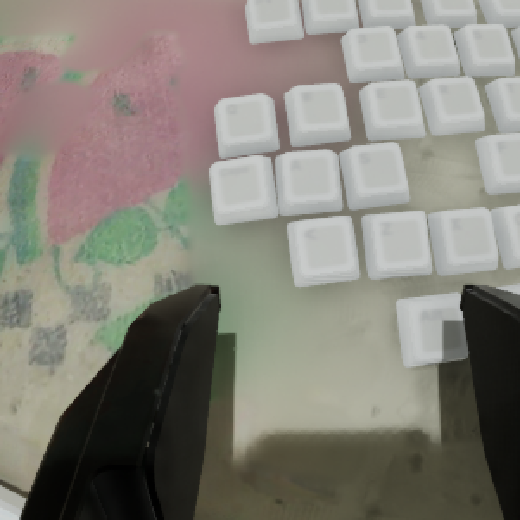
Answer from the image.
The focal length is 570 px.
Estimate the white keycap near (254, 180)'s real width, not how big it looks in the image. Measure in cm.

1.6 centimetres

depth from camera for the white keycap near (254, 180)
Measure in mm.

135 millimetres

